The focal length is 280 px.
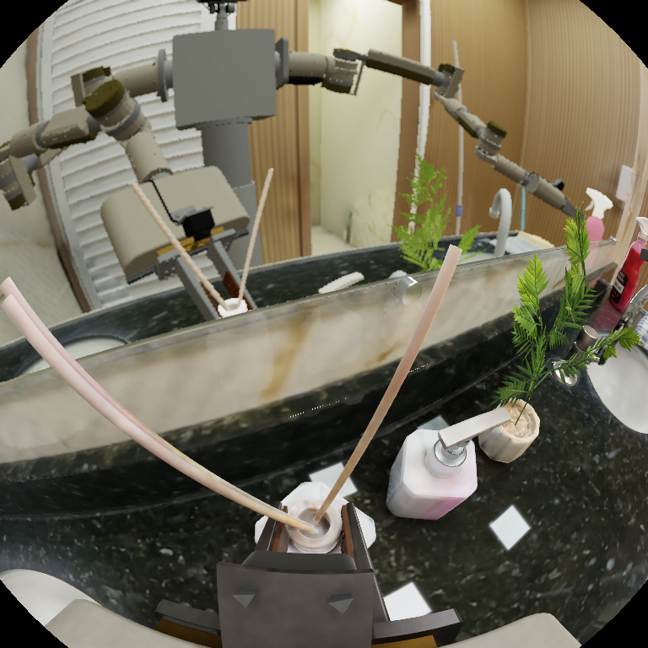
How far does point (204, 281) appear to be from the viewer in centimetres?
13.0

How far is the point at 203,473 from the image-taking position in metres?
0.070

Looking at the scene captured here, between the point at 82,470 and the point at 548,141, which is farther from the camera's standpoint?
the point at 548,141

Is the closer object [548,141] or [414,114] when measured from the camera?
[414,114]

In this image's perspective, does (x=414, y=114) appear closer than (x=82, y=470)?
Yes

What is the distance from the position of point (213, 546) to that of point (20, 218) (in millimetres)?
266

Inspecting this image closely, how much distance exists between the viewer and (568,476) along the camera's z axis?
8.00 inches

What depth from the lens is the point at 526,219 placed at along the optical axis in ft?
0.697

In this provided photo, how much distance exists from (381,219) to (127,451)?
0.784 ft

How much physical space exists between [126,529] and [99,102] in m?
0.319

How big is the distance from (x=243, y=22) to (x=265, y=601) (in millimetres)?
176

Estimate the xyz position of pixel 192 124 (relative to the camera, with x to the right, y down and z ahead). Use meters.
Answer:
(-0.053, -0.081, 0.087)

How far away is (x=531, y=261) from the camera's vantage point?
0.192 metres

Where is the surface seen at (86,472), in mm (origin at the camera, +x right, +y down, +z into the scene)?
(-184, 115, 144)

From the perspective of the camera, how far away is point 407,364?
0.247 feet

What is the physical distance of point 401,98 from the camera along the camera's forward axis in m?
0.112

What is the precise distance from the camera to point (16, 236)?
70mm

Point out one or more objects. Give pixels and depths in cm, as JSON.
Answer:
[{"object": "thin pale pink rod", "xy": [137, 434], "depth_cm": 5.4}, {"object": "cream pot", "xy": [499, 441], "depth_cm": 22.3}, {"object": "wooden diffuser reeds", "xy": [432, 304], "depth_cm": 6.8}, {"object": "white soap dispenser", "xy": [429, 488], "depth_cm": 16.3}, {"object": "red cleaner bottle", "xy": [623, 294], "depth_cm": 43.7}]
